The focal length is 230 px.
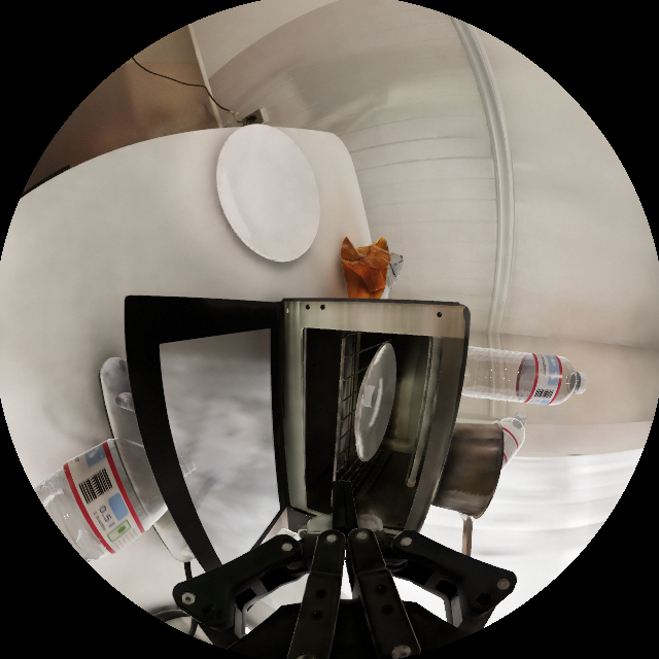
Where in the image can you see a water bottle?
[527,383]

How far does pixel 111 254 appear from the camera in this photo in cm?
10.2

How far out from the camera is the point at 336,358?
0.344m

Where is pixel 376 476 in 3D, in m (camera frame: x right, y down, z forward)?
(0.077, 0.242, 0.325)

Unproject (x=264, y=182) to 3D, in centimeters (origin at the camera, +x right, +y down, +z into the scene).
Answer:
(-7.3, -16.4, 21.6)

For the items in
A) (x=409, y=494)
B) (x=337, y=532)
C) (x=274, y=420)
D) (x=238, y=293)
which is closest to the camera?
(x=337, y=532)

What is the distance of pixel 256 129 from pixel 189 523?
363mm

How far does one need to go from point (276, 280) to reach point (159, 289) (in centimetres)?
13.9

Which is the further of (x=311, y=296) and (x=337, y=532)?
(x=311, y=296)

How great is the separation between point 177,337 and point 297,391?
0.151 meters

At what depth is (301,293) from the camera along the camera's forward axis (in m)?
0.304

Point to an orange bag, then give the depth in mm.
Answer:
(372, 262), 408 mm

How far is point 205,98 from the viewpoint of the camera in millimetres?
622

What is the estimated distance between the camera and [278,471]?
241 millimetres

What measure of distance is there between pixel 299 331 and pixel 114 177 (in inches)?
8.67

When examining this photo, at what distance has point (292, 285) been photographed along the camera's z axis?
0.287 m

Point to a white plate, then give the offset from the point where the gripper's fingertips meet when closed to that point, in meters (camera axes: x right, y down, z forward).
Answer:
(262, 194), offset (-0.081, -0.245, 0.102)

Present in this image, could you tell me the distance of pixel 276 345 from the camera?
9.18 inches

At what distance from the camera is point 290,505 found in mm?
261

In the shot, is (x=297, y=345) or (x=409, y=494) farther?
(x=409, y=494)
